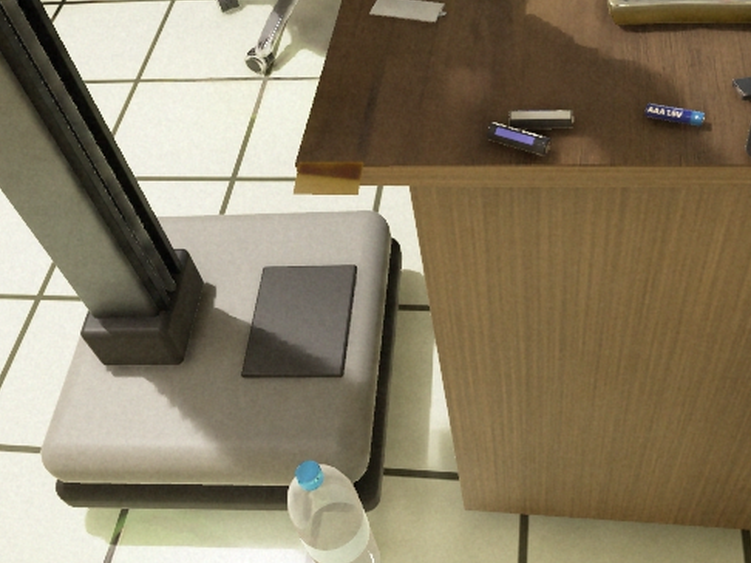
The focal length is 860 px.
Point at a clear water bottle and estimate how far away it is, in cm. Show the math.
Position in the image: (343, 534)
Edge pixels: (304, 545), (366, 514)
Size in pixels = √((366 − 304)² + (545 − 514)²) = 69 px
Real size ≈ 8.6 cm
Depth = focal length × real size ÷ size in pixels = 860 × 8.6 ÷ 69 = 107.2 cm
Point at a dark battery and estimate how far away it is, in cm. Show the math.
Position in the image: (507, 136)
Edge pixels: (488, 130), (549, 147)
Size in pixels = √((549 − 488)² + (147 − 130)²) = 63 px
Real size ≈ 5.0 cm
Depth = focal length × real size ÷ size in pixels = 860 × 5.0 ÷ 63 = 68.3 cm
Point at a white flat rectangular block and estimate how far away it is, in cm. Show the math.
Position in the image: (424, 11)
Edge pixels: (375, 4), (444, 13)
Size in pixels = √((444 − 375)² + (13 − 4)²) = 70 px
Real size ≈ 6.8 cm
Depth = focal length × real size ÷ size in pixels = 860 × 6.8 ÷ 70 = 83.5 cm
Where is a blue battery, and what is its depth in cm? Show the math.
Position in the image: (669, 115)
Edge pixels: (646, 109), (704, 119)
Size in pixels = √((704 − 646)² + (119 − 109)²) = 59 px
Real size ≈ 4.4 cm
Depth = focal length × real size ÷ size in pixels = 860 × 4.4 ÷ 59 = 64.1 cm
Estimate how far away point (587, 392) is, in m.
0.96
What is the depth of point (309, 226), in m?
1.39
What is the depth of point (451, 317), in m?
0.87
